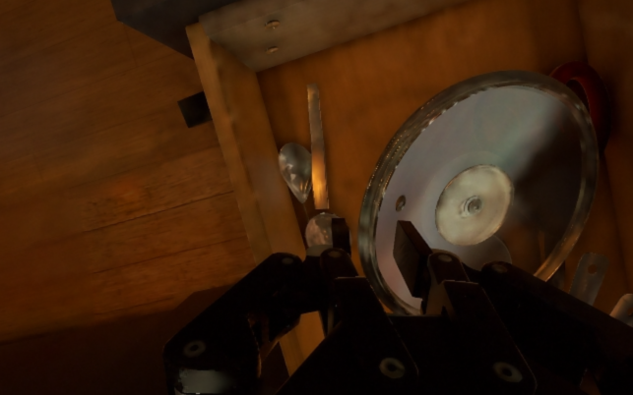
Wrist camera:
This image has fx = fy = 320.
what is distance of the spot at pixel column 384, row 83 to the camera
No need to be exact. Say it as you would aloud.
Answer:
Twenty-six centimetres
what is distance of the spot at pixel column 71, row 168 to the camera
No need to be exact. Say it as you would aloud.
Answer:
Ninety-eight centimetres
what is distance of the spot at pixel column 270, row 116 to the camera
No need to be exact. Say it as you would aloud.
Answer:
Twenty-seven centimetres
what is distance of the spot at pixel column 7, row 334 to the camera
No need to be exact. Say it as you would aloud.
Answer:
One hundred eleven centimetres
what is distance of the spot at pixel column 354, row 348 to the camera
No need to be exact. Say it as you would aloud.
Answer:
Eight centimetres
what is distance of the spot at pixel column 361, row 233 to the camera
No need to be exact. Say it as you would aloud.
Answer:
Nineteen centimetres
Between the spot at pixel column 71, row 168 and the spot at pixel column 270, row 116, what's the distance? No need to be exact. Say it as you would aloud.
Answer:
One hundred one centimetres
